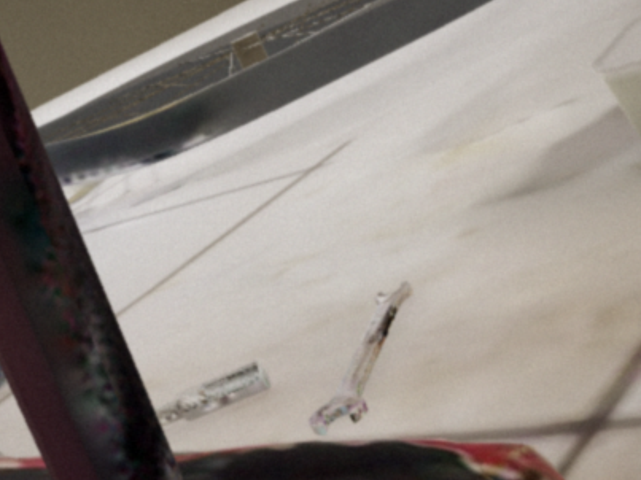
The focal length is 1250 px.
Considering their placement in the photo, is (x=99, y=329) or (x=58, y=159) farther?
(x=58, y=159)

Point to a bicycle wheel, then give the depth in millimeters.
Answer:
(374, 11), 1277 millimeters

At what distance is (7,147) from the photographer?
25.9 cm

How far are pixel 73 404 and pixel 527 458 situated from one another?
0.119 m

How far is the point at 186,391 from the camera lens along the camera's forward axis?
0.564m

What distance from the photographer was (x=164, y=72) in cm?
183.5

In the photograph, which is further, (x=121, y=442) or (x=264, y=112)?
(x=264, y=112)

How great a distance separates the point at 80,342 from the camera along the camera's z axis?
0.894 feet

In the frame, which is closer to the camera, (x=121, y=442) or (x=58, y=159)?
(x=121, y=442)

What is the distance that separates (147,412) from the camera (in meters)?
0.286

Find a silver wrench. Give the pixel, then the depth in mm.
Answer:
(368, 347), 544 mm

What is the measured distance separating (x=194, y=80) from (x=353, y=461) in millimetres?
1557

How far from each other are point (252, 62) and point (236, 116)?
13.49 inches

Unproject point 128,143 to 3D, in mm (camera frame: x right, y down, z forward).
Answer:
(-187, -94, 1224)

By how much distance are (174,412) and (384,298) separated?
113 mm

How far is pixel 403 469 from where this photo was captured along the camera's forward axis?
31.2cm

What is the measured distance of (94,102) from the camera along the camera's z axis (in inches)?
69.69

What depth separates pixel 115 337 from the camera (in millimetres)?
280

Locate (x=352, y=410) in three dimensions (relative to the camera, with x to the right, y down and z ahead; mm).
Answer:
(12, 66, 485)
